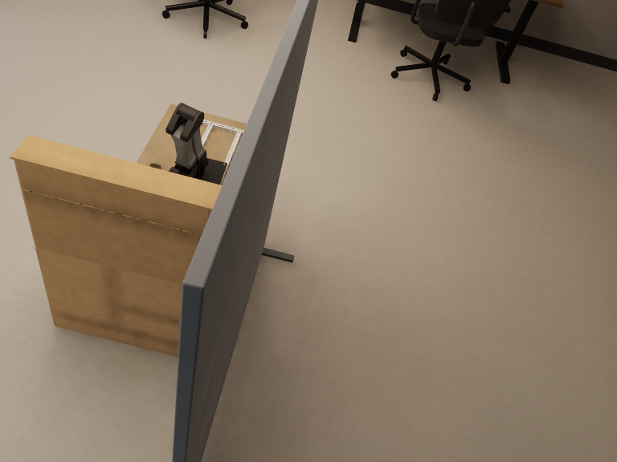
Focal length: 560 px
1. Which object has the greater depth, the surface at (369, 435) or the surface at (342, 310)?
surface at (342, 310)
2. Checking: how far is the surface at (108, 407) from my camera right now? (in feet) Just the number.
7.3
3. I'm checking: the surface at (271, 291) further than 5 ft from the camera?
Yes.
